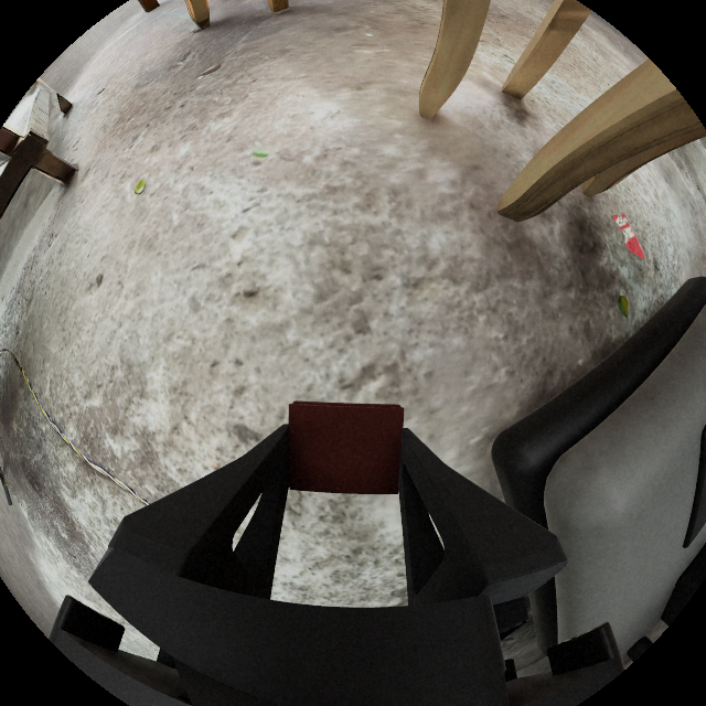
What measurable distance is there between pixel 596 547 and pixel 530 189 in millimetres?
301

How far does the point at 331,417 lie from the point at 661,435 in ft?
0.72

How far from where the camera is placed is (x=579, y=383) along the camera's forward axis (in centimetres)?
22.1

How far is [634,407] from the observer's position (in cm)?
14.2

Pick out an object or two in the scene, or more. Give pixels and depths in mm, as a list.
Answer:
- dark red square block (325, 429): 106 mm
- red white scrap (633, 245): 275 mm
- light wooden round top stool (562, 161): 153 mm

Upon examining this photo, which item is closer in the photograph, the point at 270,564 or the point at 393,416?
the point at 270,564

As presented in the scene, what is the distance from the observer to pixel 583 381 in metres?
0.22

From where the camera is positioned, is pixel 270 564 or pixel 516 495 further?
pixel 516 495

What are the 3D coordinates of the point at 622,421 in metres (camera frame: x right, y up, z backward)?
(0.198, -0.051, -0.141)

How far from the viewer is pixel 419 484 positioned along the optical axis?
0.250 ft

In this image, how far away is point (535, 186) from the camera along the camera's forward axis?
0.655 feet

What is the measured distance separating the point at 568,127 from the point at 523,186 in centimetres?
8.6

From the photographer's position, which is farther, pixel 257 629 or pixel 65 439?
pixel 65 439

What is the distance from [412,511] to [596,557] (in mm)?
167

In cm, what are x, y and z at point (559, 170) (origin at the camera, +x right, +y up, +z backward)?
(17.3, 15.3, -16.3)

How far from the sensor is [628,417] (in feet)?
0.46

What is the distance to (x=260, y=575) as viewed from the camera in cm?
7.1

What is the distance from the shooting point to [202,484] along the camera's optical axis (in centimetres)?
5.7
